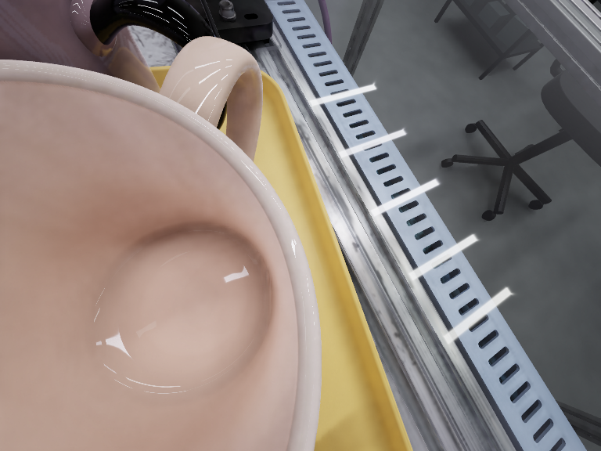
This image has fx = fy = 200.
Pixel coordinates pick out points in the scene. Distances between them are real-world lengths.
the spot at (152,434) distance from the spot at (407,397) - 0.131 metres
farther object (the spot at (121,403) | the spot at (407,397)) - The spot at (407,397)
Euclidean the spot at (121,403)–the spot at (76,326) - 0.035 metres
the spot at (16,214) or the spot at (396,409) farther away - The spot at (396,409)
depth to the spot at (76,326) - 0.077 metres
